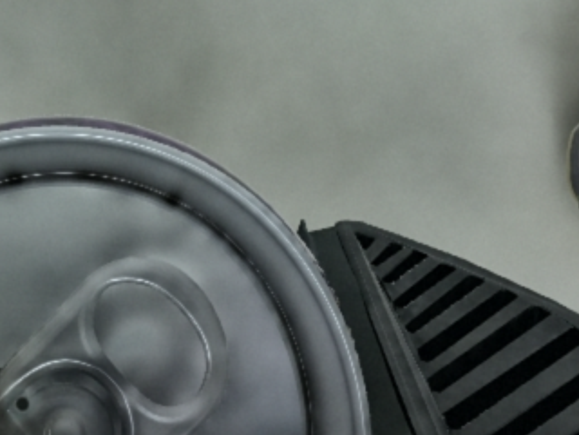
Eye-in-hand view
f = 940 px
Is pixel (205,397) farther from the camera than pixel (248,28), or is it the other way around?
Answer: Pixel (248,28).
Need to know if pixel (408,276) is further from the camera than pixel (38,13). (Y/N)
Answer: N.
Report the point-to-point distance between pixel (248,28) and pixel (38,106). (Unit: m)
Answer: 0.066m.
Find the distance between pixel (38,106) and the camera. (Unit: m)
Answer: 0.269m.
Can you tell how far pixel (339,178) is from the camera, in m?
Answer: 0.284m.
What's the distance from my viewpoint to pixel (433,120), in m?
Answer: 0.288m.
